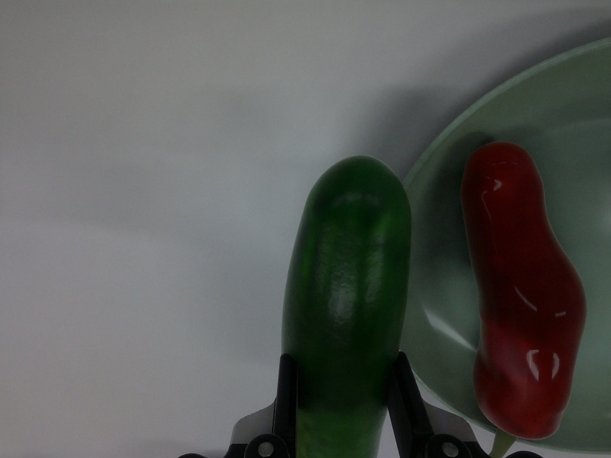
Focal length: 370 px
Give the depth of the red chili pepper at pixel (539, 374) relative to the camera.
15.5 centimeters
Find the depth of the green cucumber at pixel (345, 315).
12.0 centimeters
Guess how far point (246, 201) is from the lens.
20.6 centimeters
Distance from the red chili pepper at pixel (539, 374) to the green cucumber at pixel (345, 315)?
9.8 centimeters
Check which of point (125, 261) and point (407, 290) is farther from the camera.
Point (125, 261)
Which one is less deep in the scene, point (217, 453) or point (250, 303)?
Point (250, 303)
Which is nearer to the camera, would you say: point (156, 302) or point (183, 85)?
Point (183, 85)
